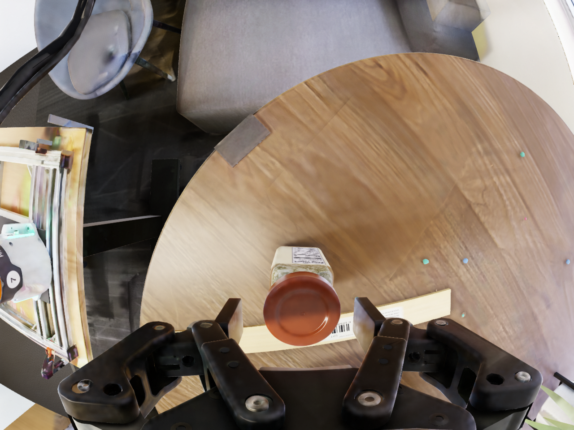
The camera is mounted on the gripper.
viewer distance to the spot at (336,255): 0.255m
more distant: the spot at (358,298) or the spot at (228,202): the spot at (228,202)
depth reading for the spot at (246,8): 0.843m
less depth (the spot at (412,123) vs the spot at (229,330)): the spot at (229,330)
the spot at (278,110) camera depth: 0.247m
